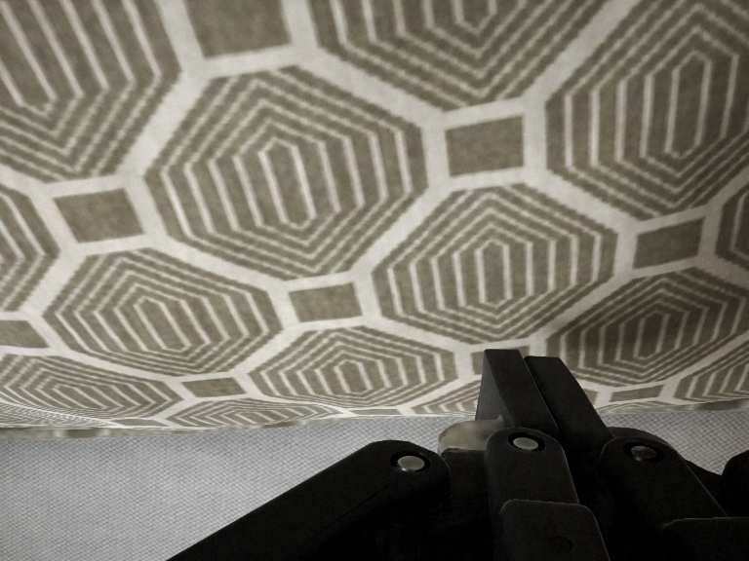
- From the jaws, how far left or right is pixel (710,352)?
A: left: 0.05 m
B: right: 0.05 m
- B: right: 0.05 m
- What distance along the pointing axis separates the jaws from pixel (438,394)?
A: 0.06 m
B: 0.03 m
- B: 0.03 m
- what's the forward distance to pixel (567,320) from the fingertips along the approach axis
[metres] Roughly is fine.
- 0.01 m
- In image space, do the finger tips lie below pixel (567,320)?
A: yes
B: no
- A: yes
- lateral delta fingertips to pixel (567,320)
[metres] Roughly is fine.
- right: 0.01 m
